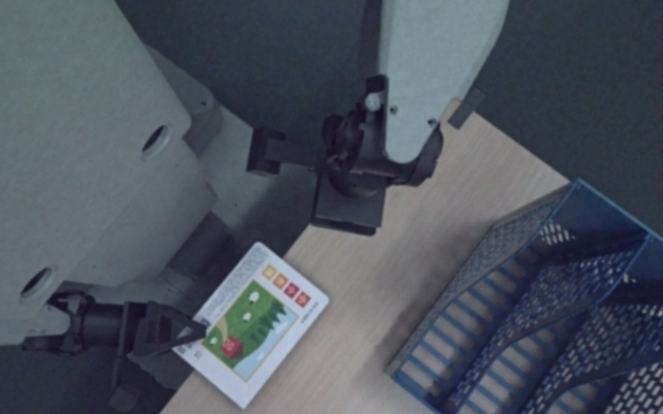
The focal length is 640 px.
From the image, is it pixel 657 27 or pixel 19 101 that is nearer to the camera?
pixel 19 101

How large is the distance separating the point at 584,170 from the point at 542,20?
39.7 cm

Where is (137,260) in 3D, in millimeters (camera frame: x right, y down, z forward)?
(-237, 66, 778)

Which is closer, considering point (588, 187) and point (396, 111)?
point (396, 111)

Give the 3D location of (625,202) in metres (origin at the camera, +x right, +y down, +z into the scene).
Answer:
(0.707, -0.012, 1.538)

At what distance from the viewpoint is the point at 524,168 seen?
888mm

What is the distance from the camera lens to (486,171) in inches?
34.89

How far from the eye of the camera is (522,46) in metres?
1.60

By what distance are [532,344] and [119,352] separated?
53.0 cm

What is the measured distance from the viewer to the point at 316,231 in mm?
868

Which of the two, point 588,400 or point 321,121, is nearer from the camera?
point 588,400

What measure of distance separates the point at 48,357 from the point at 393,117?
1282 mm

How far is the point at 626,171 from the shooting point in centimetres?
155.0

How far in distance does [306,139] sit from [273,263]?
74.3cm

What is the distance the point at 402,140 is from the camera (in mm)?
457

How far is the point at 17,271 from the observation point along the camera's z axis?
1.227ft

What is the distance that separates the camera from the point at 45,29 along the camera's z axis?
0.26 metres
